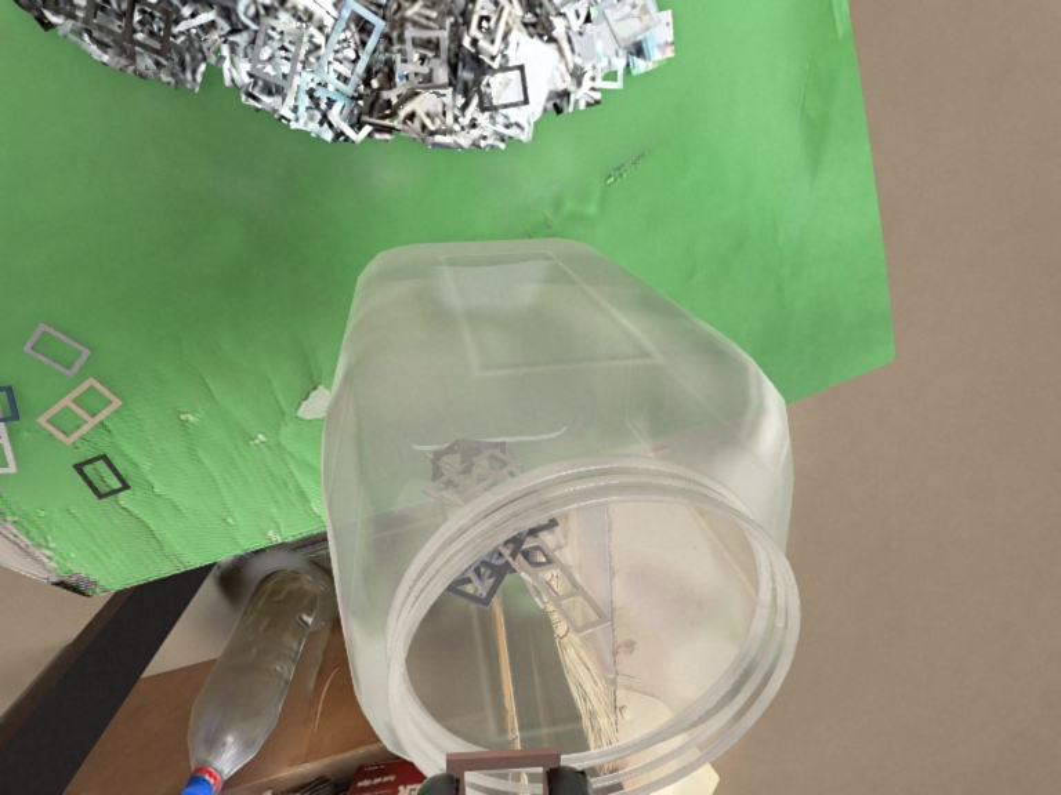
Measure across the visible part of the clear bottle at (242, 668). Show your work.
Real size ≈ 8.4 cm
Opposite edges: (218, 656), (287, 692)
Size in pixels = sqrt((287 - 218)^2 + (692 - 656)^2) = 78 px
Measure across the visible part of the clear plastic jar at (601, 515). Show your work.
Real size ≈ 9.3 cm
Opposite edges: (326, 527), (790, 508)
Size in pixels = sqrt((790 - 326)^2 + (527 - 508)^2) = 464 px
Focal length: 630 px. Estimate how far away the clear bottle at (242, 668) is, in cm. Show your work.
Depth = focal length * real size / size in pixels = 630 * 8.4 / 78 = 67.8 cm
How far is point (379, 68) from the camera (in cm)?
23.5
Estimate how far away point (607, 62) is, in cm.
24.6
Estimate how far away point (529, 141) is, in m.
0.249
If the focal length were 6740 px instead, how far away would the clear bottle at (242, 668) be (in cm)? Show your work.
Depth = focal length * real size / size in pixels = 6740 * 8.4 / 78 = 725.8 cm
